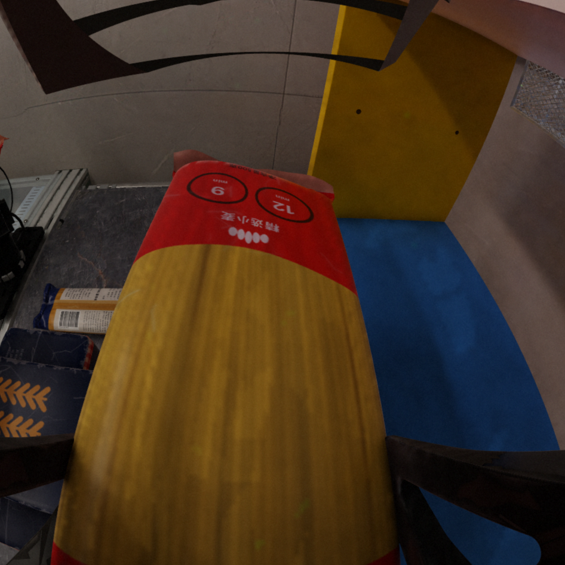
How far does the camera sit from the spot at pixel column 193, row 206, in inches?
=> Roughly 4.6 inches
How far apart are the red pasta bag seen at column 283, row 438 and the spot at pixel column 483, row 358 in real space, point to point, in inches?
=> Roughly 10.7 inches
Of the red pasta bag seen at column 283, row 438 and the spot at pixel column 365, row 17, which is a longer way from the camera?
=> The spot at pixel column 365, row 17
